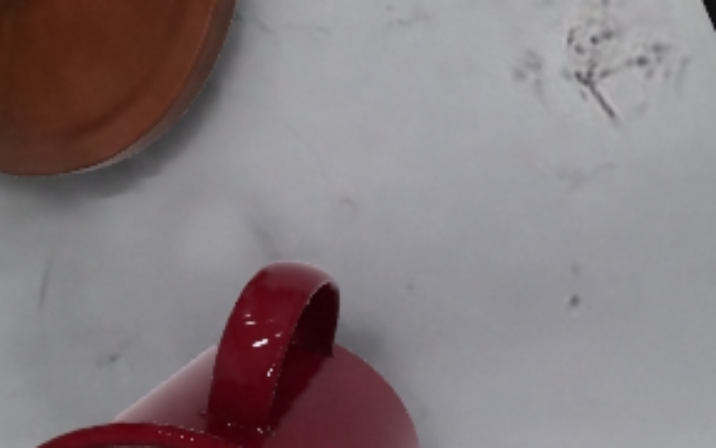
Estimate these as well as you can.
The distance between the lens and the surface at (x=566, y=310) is 23.5 cm.
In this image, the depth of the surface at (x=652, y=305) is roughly 22.8 cm.
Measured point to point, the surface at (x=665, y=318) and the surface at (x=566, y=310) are 3.2 cm apart.
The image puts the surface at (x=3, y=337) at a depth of 28.8 cm.
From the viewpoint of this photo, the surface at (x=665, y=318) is 22.8 cm away.
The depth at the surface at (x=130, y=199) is 26.6 cm.
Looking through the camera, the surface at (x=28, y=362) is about 28.8 cm away.
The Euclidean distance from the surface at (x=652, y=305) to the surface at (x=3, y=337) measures 24.8 cm.
